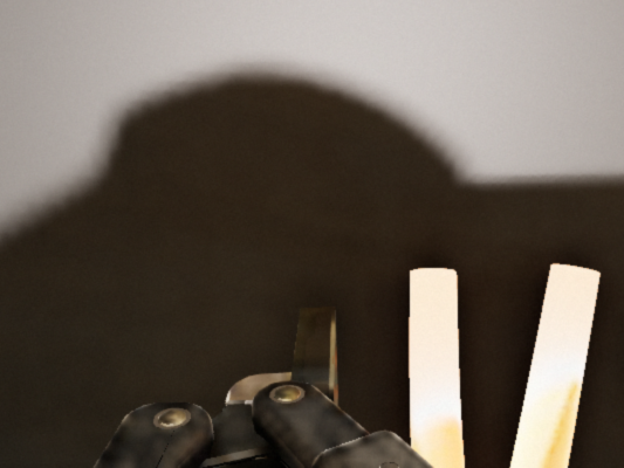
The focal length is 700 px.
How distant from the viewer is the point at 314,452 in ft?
0.327

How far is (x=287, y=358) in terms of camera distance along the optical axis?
0.193 metres

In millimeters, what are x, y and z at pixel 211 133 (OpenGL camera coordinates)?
(-27, 27, -186)

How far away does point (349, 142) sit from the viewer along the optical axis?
184mm

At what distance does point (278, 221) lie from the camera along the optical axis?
0.188 meters

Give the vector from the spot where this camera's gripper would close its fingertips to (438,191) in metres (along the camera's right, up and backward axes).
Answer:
(-0.007, 0.034, -0.017)

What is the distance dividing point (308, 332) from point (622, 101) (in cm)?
10.3

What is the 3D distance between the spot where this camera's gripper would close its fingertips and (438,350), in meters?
0.014

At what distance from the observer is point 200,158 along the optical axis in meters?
0.187

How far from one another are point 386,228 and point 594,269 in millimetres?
56

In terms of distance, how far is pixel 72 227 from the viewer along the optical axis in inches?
7.54

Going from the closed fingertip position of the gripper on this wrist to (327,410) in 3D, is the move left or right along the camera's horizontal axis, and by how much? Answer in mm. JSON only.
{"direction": "left", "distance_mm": 38}

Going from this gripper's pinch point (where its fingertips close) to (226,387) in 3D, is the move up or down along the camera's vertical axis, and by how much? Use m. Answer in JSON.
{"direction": "down", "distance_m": 0.021}

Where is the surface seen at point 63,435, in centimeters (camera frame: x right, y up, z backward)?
(-7.1, -5.8, -20.0)

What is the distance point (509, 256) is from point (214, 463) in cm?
10.7

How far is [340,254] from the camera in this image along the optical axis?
7.42 inches

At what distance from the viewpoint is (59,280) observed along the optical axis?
0.635 feet

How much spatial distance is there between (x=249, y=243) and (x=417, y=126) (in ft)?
0.179

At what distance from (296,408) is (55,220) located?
110 mm

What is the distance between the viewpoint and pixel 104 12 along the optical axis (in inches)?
7.22

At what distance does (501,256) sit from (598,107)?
0.046m

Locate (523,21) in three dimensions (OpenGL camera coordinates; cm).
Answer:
(5.4, 5.4, -17.8)
